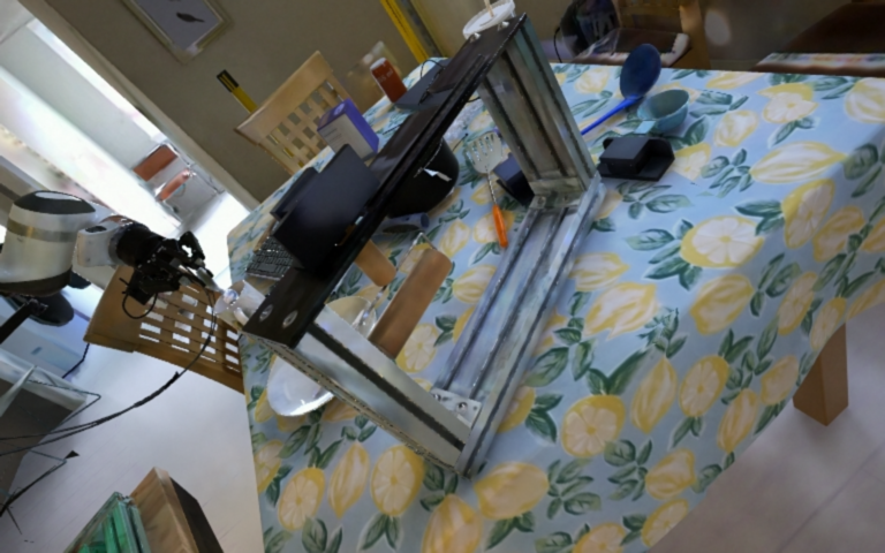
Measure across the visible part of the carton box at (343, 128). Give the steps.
Actual span ≈ 16.2 cm
Edges: (330, 110), (367, 161)
Apparent span = sqrt((367 - 330)^2 + (161 - 110)^2) = 63 px
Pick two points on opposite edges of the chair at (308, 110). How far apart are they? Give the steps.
Actual span ≈ 37.9 cm
Edges: (265, 151), (339, 83)
Apparent span = sqrt((339 - 265)^2 + (151 - 83)^2) = 100 px
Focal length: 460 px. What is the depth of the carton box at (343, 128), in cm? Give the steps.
Distance = focal length * actual span / apparent span = 460 * 16.2 / 63 = 118.3 cm
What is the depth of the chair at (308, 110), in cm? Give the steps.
Distance = focal length * actual span / apparent span = 460 * 37.9 / 100 = 174.3 cm
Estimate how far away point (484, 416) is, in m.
0.482
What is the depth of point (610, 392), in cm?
47.1
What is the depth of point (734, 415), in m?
0.573
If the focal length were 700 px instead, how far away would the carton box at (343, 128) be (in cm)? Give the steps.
Distance = focal length * actual span / apparent span = 700 * 16.2 / 63 = 180.0 cm
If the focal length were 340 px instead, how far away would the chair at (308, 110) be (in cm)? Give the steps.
Distance = focal length * actual span / apparent span = 340 * 37.9 / 100 = 128.9 cm
